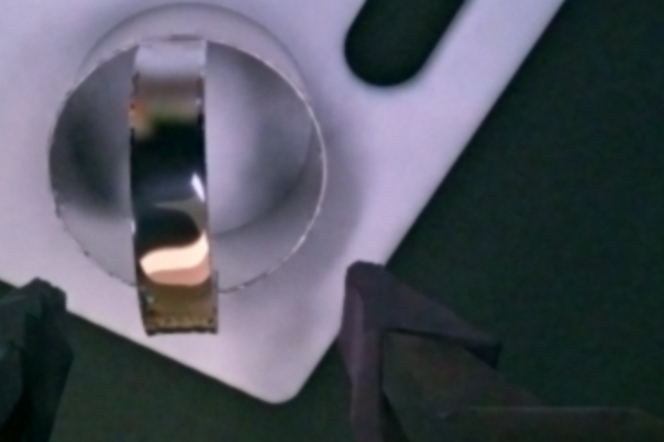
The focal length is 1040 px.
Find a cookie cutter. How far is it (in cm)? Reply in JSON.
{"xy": [166, 237], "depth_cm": 19.7}
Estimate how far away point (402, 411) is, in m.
0.13
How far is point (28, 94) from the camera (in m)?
0.27
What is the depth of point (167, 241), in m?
0.20
